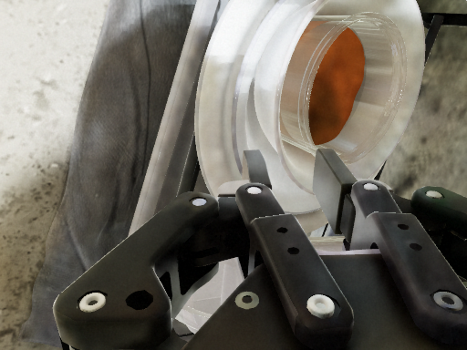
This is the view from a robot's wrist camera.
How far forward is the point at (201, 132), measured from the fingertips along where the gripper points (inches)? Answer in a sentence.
The fingertips would draw level with the point at (201, 132) after a forward move of 2.7 inches.
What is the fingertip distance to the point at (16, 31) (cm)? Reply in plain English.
Straight-line range from the fingertips to the point at (16, 31): 20.3 centimeters.
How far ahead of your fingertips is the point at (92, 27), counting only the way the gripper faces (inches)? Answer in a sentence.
Along where the gripper points, the separation between its tips and the point at (92, 27) is 5.6 inches.
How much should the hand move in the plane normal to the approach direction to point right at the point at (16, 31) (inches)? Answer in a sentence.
Aligning the claw with the point at (16, 31) in the end effector's frame takes 6.2 inches to the left and 1.9 inches up.
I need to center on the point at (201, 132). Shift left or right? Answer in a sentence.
In this image, the point at (201, 132) sits on the gripper's left.
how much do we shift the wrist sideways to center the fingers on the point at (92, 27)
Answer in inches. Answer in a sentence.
Taken left-right from the claw, the point at (92, 27) is located 4.6 inches to the left.
